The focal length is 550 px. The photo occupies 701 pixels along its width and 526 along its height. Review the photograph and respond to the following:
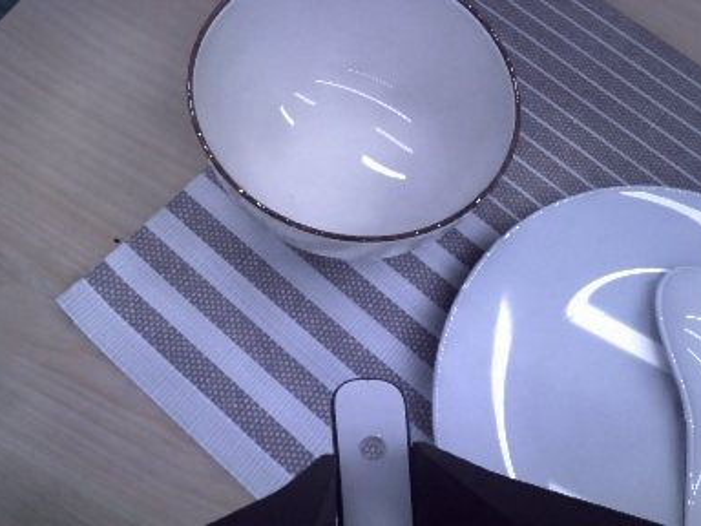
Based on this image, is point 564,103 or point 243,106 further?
point 564,103

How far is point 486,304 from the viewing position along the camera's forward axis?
22.4 centimetres

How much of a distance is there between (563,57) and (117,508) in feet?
0.952

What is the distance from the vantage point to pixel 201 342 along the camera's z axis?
0.727 feet

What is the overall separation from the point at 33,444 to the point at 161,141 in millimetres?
136

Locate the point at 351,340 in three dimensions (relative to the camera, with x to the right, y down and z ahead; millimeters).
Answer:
(0, 32, 228)

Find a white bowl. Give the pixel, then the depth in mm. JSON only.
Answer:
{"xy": [433, 125], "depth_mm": 244}

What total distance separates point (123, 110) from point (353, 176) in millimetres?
112

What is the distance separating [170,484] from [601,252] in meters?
0.199

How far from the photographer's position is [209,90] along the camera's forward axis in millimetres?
202

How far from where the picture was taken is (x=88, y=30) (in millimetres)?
268

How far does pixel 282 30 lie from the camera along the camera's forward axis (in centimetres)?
22.7

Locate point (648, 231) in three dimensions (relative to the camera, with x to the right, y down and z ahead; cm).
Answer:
(13.0, -1.4, 24.3)

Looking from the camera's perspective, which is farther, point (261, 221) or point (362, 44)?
point (362, 44)

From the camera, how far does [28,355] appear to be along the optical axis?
0.708 feet

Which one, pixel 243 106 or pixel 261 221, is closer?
pixel 261 221

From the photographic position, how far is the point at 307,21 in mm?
229

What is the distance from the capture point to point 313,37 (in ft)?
0.776
